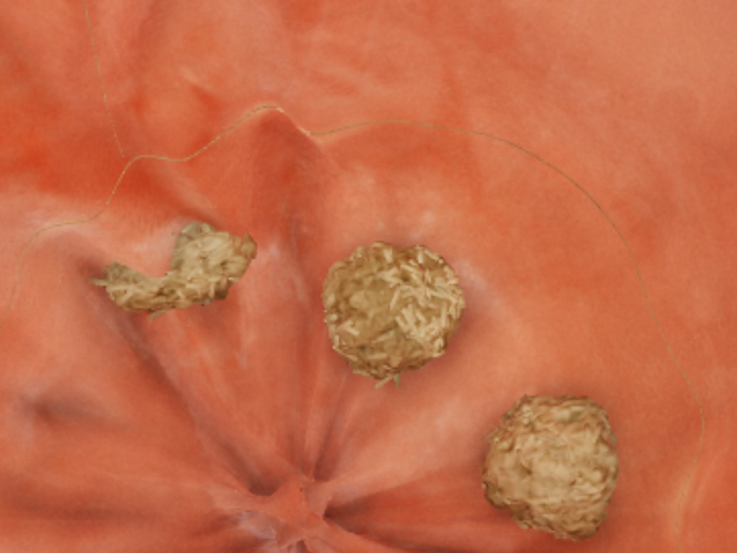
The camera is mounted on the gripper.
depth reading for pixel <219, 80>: 367 millimetres
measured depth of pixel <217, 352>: 430 millimetres
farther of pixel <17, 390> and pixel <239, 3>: pixel <17, 390>
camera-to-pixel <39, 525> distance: 398 millimetres
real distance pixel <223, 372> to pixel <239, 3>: 118 millimetres
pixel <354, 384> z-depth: 438 millimetres
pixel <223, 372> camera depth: 428 millimetres
